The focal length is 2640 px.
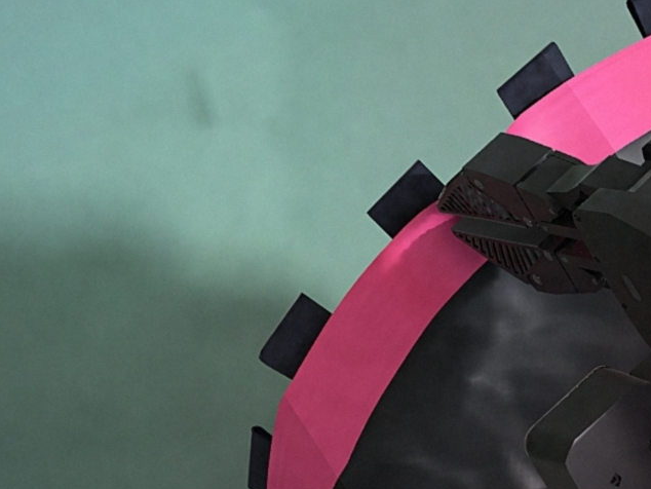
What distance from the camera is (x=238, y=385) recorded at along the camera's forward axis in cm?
179.3

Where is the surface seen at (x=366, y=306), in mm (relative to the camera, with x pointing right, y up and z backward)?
(18, -28, -1189)

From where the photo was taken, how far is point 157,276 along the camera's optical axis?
5.928ft

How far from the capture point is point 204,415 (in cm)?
179.1

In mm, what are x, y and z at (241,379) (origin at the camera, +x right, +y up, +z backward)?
(-57, -92, -1793)

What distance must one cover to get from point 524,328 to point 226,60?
2.213 ft

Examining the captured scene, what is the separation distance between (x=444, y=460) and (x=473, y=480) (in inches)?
0.64

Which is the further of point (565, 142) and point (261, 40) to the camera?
point (261, 40)

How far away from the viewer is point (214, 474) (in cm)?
178.5

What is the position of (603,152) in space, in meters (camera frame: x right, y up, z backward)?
(0.124, 0.041, -1.188)

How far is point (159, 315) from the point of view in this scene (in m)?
1.803

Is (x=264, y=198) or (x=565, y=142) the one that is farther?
(x=264, y=198)

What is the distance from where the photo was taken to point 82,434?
179.4cm

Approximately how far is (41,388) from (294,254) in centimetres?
19.6

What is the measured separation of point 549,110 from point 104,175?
0.679 m

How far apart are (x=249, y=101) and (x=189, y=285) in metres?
0.134

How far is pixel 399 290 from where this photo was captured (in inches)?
46.82

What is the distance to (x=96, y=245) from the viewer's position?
1812 mm

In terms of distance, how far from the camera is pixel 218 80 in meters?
1.825

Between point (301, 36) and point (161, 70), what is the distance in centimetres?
9.9
